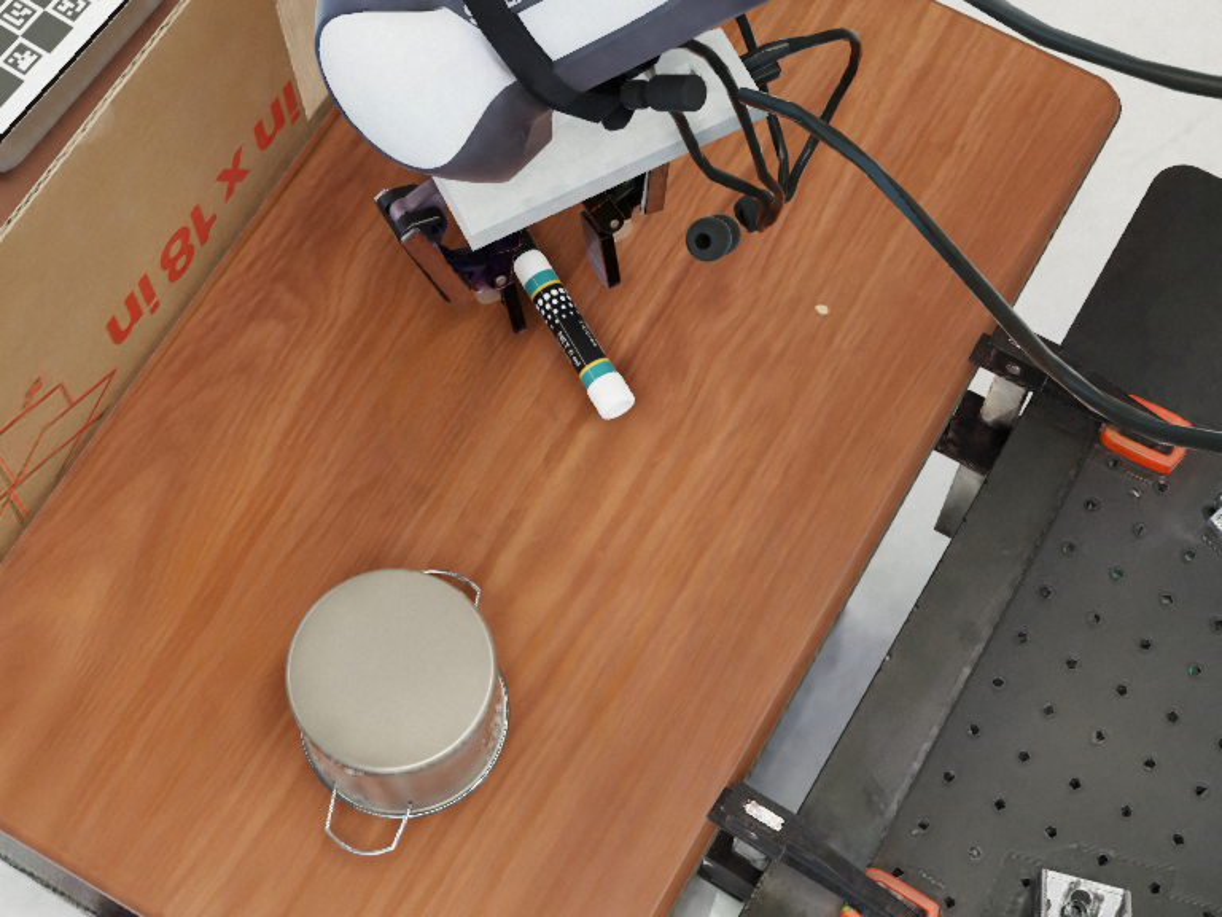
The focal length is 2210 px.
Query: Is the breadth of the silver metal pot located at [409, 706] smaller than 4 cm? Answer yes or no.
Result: No
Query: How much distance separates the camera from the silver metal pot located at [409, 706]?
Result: 93.2 cm
